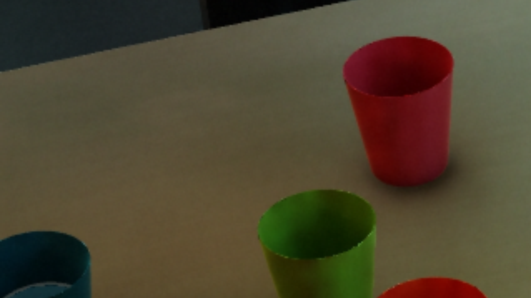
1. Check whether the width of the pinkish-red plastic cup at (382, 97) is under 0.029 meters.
Nope
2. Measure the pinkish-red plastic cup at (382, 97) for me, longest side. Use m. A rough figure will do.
Best guess, 0.1 meters.
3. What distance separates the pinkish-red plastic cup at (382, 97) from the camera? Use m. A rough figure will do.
It's 2.0 meters away.
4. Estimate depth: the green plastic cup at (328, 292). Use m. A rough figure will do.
Around 1.9 meters.
